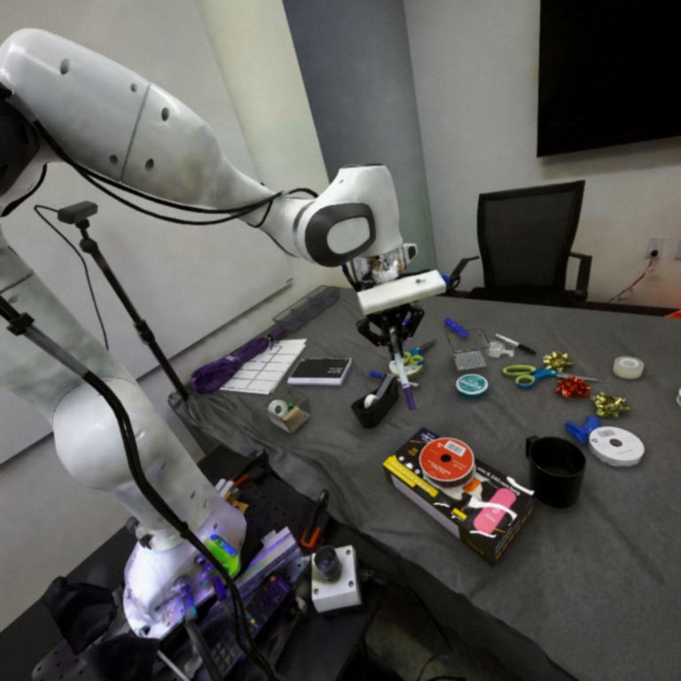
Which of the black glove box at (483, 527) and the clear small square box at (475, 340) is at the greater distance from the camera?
The clear small square box.
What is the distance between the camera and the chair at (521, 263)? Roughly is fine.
1.8 m.
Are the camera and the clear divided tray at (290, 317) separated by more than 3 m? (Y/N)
N.
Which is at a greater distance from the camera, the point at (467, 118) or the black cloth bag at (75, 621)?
The point at (467, 118).
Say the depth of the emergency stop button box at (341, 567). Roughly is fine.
0.6 m.
